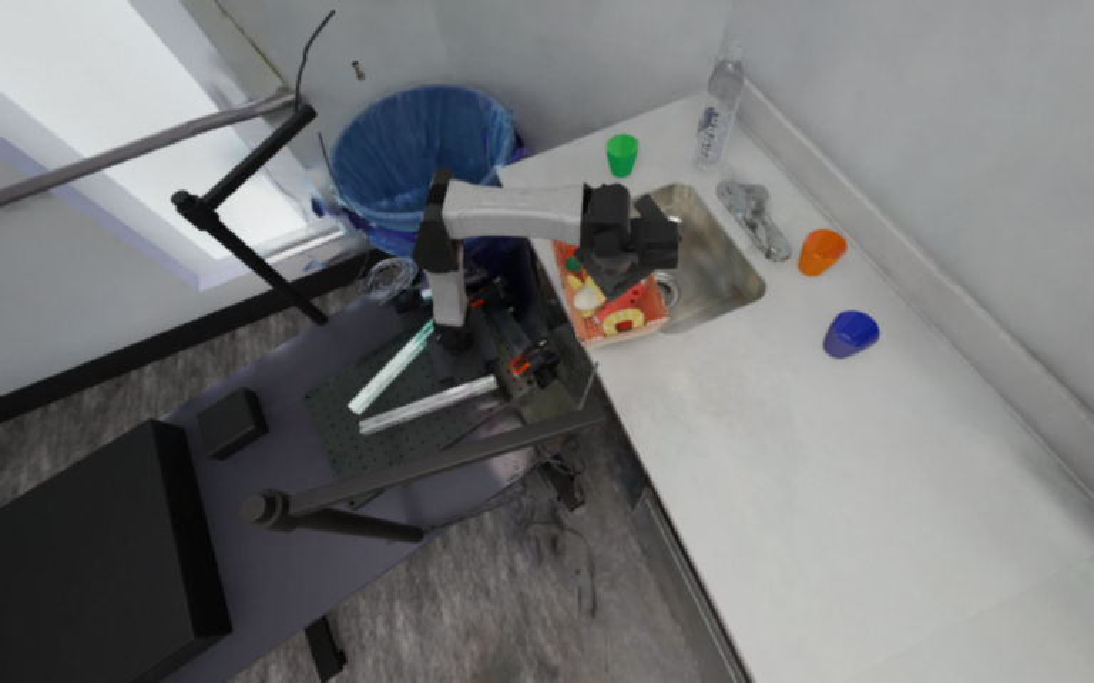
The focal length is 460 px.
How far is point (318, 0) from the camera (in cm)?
127.2
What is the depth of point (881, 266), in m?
0.952
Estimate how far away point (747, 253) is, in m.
1.013
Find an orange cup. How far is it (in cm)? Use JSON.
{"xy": [814, 252], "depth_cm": 97.6}
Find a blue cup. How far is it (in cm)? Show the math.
Pixel: (855, 335)
Opposite edges: (833, 319), (863, 349)
Size in pixels = √((863 − 833)² + (349 − 319)²) = 42 px
Physical size ≈ 7.9 cm
Depth = focal length × physical size ÷ size in pixels = 460 × 7.9 ÷ 42 = 86.5 cm
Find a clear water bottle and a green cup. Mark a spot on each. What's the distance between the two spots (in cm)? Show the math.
Clear water bottle: pixel (712, 113), depth ≈ 98.2 cm
Green cup: pixel (624, 158), depth ≈ 108.2 cm
Difference in the image plane ≈ 18.3 cm
Depth difference = 108.2 − 98.2 = 10.0 cm
Distance = √(difference in the image plane² + depth difference²) = √(18.3² + 10.0²) = 20.9 cm
